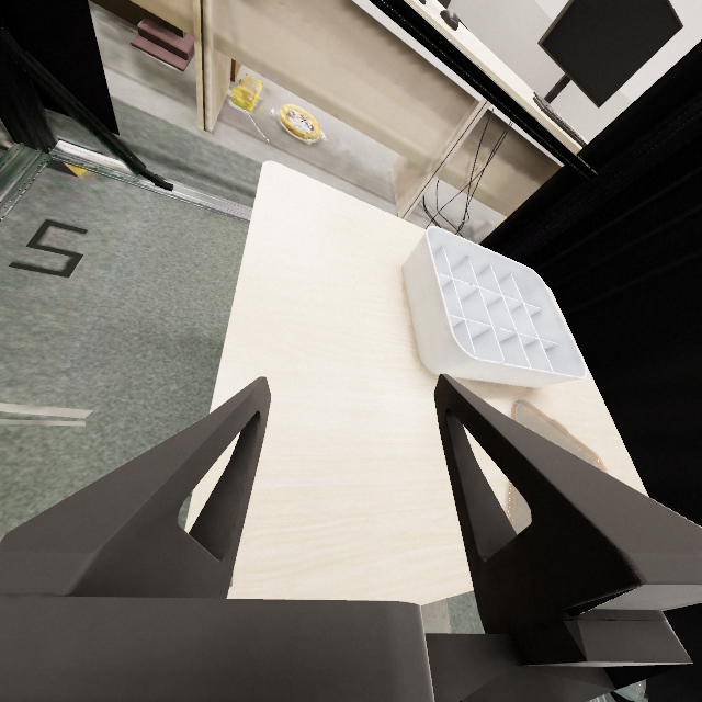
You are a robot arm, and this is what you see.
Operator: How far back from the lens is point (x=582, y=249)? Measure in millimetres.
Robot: 1269mm
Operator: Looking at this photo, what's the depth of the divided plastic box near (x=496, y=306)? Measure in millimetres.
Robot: 471mm
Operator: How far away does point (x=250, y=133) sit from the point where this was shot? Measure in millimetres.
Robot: 1396mm
